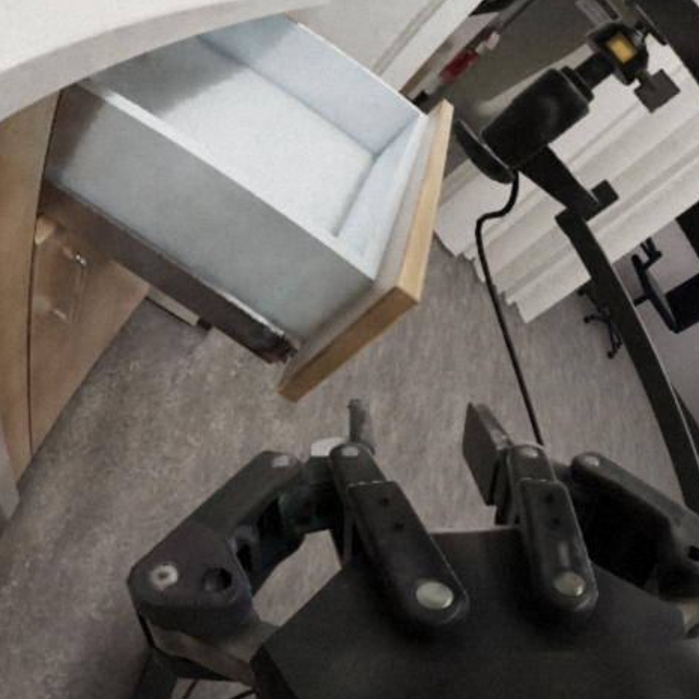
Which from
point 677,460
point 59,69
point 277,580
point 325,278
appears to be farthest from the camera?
point 277,580

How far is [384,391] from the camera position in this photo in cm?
147.3

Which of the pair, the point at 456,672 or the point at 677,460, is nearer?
the point at 456,672

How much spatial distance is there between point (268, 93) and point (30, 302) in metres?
0.394

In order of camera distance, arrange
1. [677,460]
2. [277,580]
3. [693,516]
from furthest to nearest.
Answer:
[277,580] > [677,460] > [693,516]

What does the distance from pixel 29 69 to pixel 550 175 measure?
292 mm

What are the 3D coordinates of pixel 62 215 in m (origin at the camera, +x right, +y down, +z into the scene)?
(-0.217, -0.108, 0.299)

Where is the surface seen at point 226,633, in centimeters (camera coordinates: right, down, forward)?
(-2.2, 5.1, 7.0)

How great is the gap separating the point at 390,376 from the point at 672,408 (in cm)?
119.4

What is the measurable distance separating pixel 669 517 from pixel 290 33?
0.639m

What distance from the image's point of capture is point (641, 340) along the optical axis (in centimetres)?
36.6

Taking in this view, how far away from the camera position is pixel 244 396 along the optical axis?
1157 millimetres

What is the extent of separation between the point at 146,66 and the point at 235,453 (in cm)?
85.6

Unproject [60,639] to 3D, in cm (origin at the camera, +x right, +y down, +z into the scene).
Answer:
(-54.4, 53.2, 62.7)

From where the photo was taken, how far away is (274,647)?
0.205 ft

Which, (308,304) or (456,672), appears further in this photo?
(308,304)

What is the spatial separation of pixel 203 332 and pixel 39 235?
88.5cm

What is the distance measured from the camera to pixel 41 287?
1.169 feet

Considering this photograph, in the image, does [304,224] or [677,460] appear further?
[677,460]

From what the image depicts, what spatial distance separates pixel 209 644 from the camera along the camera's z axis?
0.067 m

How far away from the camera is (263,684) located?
0.189ft

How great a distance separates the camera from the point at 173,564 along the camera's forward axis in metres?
0.075

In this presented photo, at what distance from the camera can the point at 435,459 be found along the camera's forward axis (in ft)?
4.807
